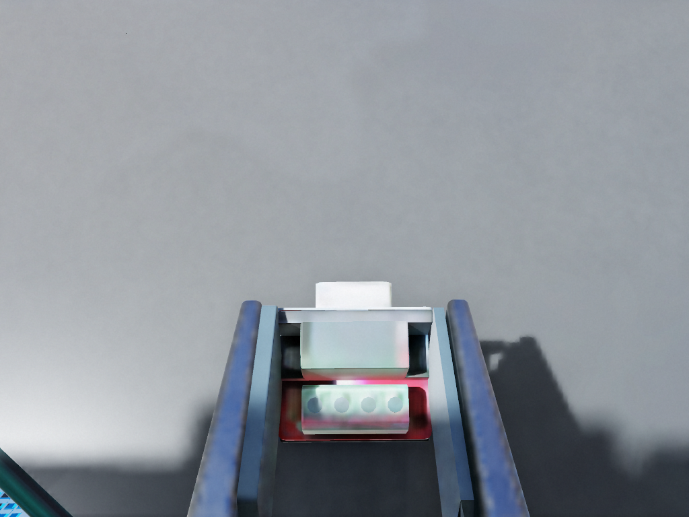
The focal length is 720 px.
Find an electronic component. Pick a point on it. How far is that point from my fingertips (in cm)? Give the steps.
Where the fingertips would meet: at (354, 341), depth ≈ 14.6 cm
Electronic component: at (339, 388), depth ≈ 13.9 cm
Forward = object depth - fingertip depth = 13.9 - 14.6 = -0.7 cm
Right of the fingertips ≈ -0.3 cm
Down from the fingertips ≈ 0.8 cm
Total distance = √(forward² + right² + down²) = √((-0.7)² + (-0.3)² + 0.8²) = 1.1 cm
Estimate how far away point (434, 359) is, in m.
0.14
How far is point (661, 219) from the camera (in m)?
0.21
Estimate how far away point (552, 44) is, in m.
0.22
